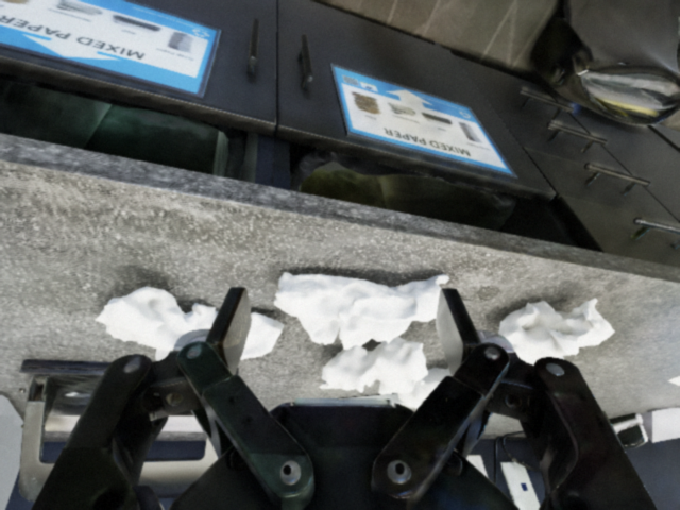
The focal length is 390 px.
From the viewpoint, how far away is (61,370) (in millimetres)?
495

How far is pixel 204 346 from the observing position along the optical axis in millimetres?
133

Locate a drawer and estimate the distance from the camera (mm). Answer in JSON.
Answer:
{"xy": [559, 141], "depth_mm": 820}

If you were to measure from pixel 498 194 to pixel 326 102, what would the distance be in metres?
0.317

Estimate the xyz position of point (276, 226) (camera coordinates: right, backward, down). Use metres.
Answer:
(-0.060, -0.369, -0.027)

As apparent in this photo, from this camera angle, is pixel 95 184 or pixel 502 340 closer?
pixel 502 340

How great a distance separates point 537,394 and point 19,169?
0.371 m

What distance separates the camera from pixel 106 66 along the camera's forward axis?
0.439m

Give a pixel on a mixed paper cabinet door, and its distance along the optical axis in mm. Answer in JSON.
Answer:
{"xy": [335, 100], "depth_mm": 587}

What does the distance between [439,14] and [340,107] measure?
26.55 inches

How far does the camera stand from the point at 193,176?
34.8 centimetres

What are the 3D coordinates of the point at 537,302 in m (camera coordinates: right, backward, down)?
(0.266, -0.523, 0.064)

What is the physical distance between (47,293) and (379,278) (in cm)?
35.5

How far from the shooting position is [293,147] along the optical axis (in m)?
0.607

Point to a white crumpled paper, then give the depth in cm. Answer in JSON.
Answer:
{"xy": [361, 301], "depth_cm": 39.2}

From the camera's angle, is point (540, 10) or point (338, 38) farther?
point (540, 10)

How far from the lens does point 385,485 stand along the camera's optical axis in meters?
0.088

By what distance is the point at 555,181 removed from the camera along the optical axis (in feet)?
2.167

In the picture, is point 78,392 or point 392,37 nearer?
point 78,392

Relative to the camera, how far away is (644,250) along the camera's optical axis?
590 millimetres
